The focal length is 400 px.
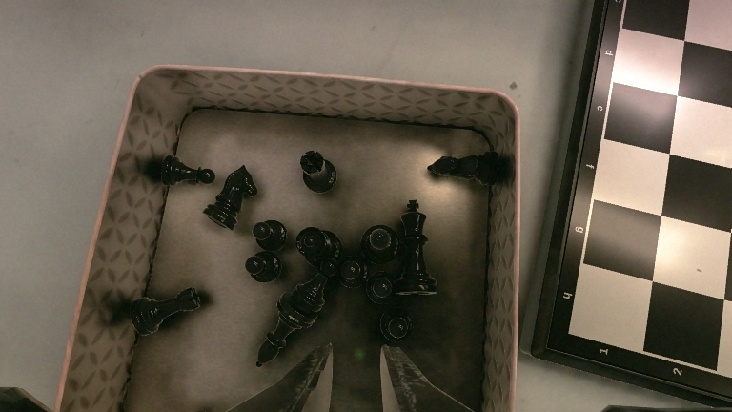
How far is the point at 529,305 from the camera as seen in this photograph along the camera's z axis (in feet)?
0.649

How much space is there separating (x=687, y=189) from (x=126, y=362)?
0.284 metres

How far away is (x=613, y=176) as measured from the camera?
0.640 feet

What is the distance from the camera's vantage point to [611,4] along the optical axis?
21.3 cm

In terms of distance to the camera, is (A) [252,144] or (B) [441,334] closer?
(B) [441,334]

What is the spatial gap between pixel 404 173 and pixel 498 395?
0.111 metres

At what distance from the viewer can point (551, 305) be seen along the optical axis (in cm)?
18.4

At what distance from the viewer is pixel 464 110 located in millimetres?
194

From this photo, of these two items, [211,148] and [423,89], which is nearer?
[423,89]

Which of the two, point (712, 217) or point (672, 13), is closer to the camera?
point (712, 217)

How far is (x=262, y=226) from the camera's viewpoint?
0.184 m

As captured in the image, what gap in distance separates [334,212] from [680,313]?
0.550 feet

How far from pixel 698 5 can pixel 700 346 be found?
174mm

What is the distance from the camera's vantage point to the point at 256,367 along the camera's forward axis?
19.5cm

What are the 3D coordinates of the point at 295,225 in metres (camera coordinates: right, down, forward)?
(-0.036, 0.010, 0.208)

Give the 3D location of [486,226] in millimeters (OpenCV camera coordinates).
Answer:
(61, 10, 204)

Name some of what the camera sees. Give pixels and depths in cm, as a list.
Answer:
- black pawn (269, 234): 18.7 cm
- black chessman (471, 170): 19.5 cm

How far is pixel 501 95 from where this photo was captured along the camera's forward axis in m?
0.170
